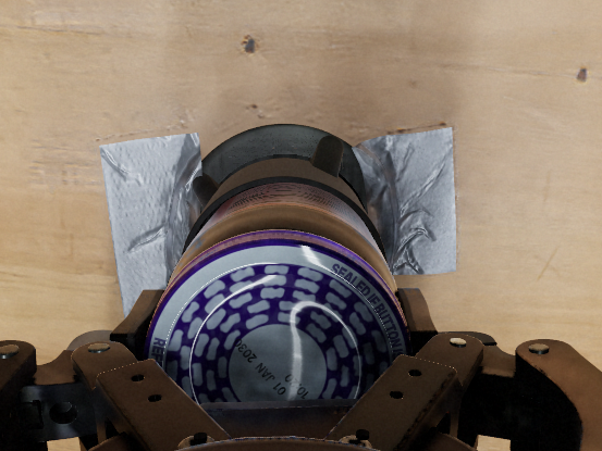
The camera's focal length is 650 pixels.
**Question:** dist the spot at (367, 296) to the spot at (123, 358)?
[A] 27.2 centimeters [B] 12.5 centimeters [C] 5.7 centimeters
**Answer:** C

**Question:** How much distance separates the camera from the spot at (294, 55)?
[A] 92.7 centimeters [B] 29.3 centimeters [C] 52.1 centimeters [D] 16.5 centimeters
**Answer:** B

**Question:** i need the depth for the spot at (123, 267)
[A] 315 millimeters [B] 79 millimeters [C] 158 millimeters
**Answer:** A

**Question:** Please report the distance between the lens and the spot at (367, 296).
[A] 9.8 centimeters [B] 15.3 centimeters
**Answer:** B

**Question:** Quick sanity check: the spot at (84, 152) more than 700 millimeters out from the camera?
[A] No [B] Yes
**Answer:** A

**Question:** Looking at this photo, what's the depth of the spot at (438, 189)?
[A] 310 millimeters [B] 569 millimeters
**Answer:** A

